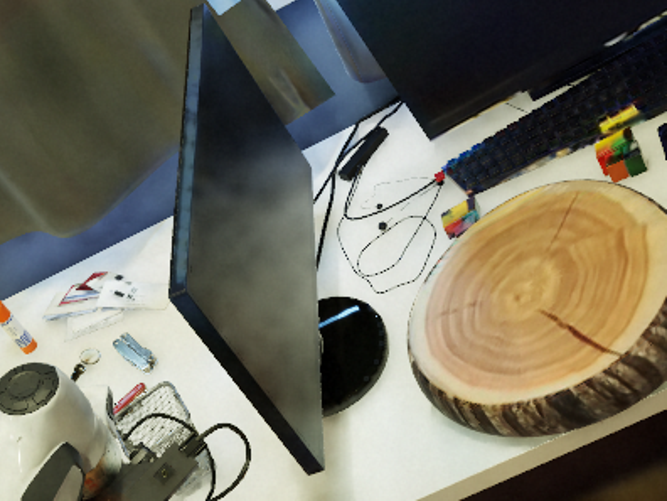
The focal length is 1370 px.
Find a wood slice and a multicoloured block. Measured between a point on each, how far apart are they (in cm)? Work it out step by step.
Wood slice: pixel (553, 267), depth ≈ 167.8 cm
Multicoloured block: pixel (455, 211), depth ≈ 190.7 cm
Difference across the image ≈ 10.3 cm
Depth difference = 190.7 - 167.8 = 22.9 cm
Total distance = sqrt(difference across the image^2 + depth difference^2) = sqrt(10.3^2 + 22.9^2) = 25.1 cm
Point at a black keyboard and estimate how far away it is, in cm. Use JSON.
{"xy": [622, 103], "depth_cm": 191.6}
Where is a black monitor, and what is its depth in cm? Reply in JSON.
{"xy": [234, 204], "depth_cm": 163.3}
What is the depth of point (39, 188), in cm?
206.8
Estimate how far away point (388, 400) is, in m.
1.754
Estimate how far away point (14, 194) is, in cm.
212.6
